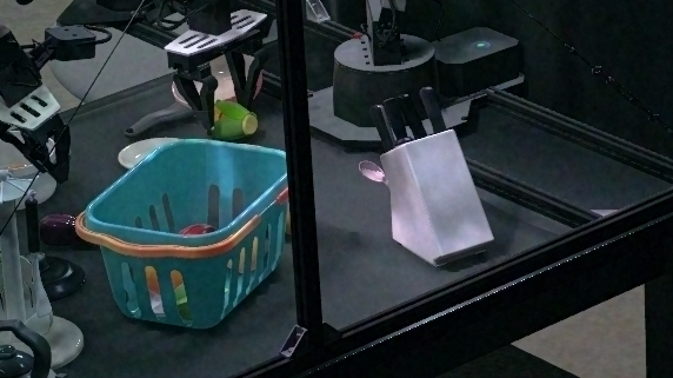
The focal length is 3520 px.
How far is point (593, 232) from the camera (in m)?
3.990
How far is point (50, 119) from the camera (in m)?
3.832
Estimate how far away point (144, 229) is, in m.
3.936
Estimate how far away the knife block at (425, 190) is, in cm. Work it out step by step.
Actual size ≈ 14.3 cm
Edges: (408, 142), (452, 261)
Size in the image = √((452 - 408)² + (261 - 142)²) = 127 px
Depth = focal length · actual size / size in the image = 3520 · 14.3 / 127 = 396.3 cm
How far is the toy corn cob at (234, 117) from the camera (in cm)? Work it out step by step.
Actual size ≈ 4.5 cm
Edges: (228, 139), (238, 104)
Size in the image = √((238 - 228)² + (139 - 104)²) = 36 px
Depth = focal length · actual size / size in the image = 3520 · 4.5 / 36 = 440.0 cm
